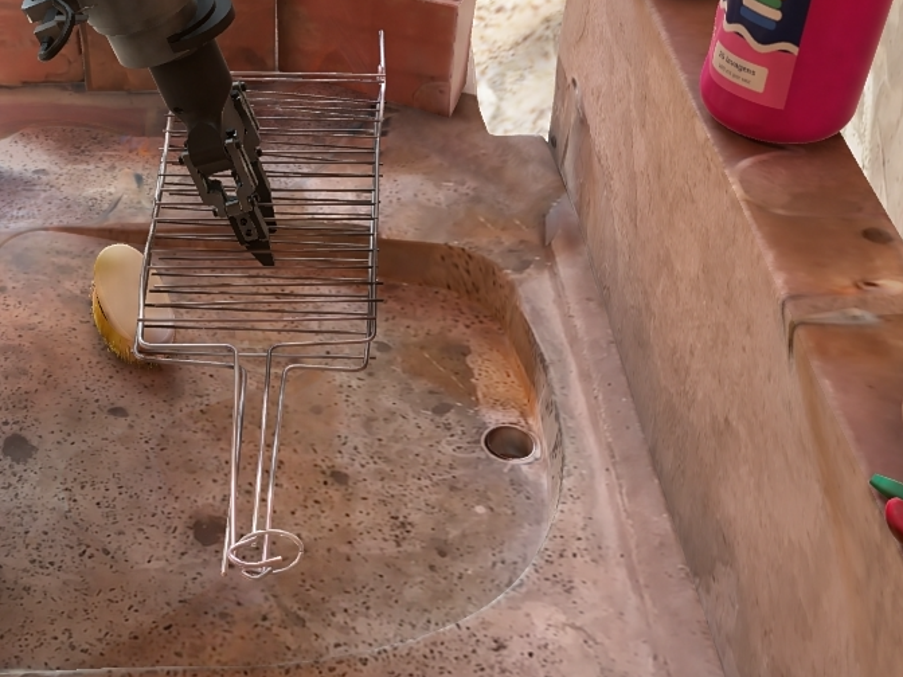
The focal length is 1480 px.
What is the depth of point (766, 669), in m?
0.882
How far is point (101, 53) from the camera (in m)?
1.423
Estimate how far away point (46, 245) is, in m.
1.254
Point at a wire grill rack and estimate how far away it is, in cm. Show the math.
Position in the image: (372, 259)
Endpoints: (139, 284), (376, 313)
Apparent span = √((376 − 139)² + (313 − 284)²) = 239 px
Real span ≈ 16.9 cm
Distance from the camera = focal length × real span ÷ apparent span = 1480 × 16.9 ÷ 239 = 104.7 cm
